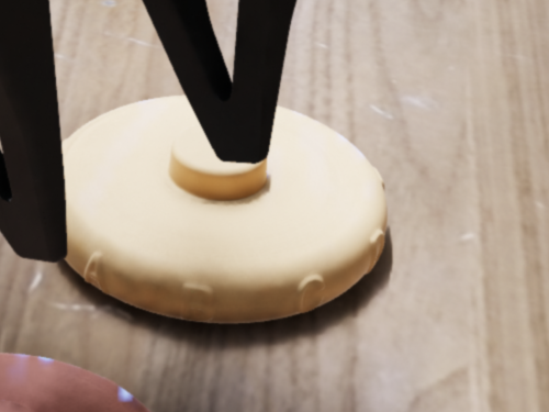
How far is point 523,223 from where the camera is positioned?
0.48 meters

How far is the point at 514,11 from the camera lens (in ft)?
1.91

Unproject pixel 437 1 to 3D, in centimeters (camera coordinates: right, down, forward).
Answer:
(5.6, -7.0, 58.4)

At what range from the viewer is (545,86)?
54.2cm

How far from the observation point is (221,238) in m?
0.42

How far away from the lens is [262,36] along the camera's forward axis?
35.7 centimetres

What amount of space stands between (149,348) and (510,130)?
0.16 m

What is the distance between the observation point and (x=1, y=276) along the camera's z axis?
1.419ft

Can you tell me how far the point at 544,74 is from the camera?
548 mm

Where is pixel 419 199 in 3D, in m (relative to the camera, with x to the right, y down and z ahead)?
(0.041, -0.002, 0.481)

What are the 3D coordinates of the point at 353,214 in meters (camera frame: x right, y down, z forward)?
(0.021, 0.002, 0.441)

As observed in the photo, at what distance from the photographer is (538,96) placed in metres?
0.54

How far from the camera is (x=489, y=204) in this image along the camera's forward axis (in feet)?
1.58
